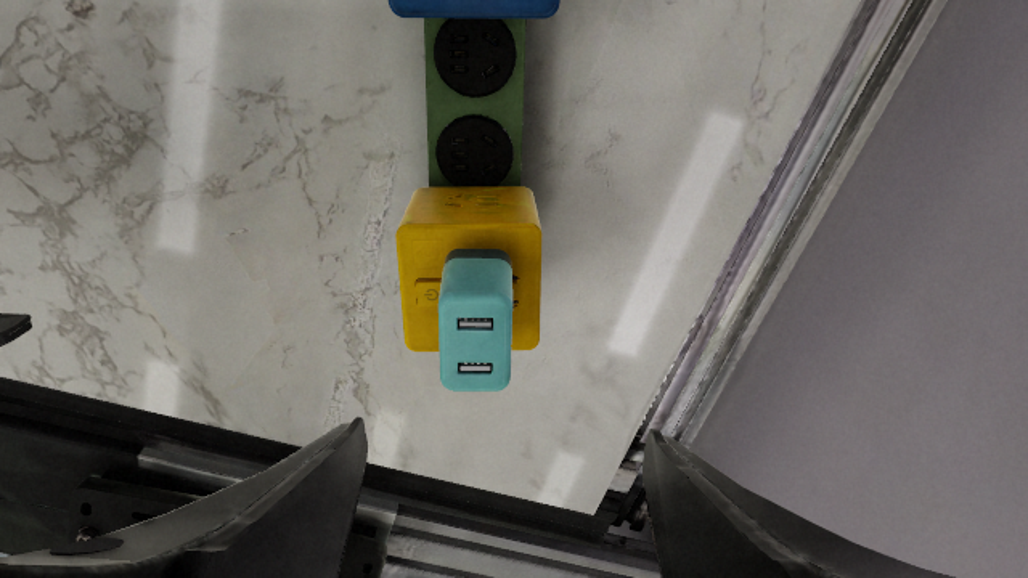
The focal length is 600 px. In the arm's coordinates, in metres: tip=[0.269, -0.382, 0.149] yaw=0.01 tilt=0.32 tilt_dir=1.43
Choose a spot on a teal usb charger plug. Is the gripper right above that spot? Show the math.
Teal usb charger plug: at (465, 304)
Going straight down, the gripper lands at: (499, 299)
Error right in the image ≈ -0.012 m
Error up in the image ≈ -0.002 m
Image right, in the arm's axes = (cos(yaw), sin(yaw)) = (cos(0.01), sin(0.01)) = (1.000, 0.010)
Image up, in the arm's axes = (-sin(yaw), cos(yaw)) = (-0.010, 1.000)
Move = error right · image right + error up · image up = -0.012 · (1.000, 0.010) + (-0.002) · (-0.010, 1.000) = (-0.012, -0.002) m
Goal = tip + move = (0.269, -0.382) + (-0.012, -0.002) = (0.257, -0.384) m
Length of the move = √((-0.012)² + (-0.002)²) = 0.012 m
Lined up (within 0.02 m)? 0.012 < 0.02, so yes
